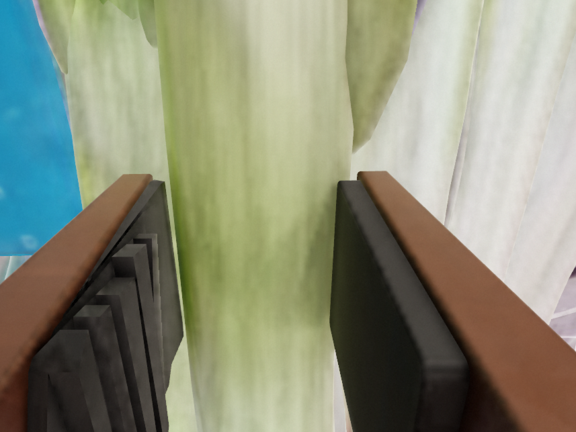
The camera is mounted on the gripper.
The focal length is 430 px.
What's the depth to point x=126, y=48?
Roughly 8.7 centimetres from the viewpoint.
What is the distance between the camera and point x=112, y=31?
Depth: 8.4 centimetres.
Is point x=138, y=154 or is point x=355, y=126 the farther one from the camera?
point x=138, y=154
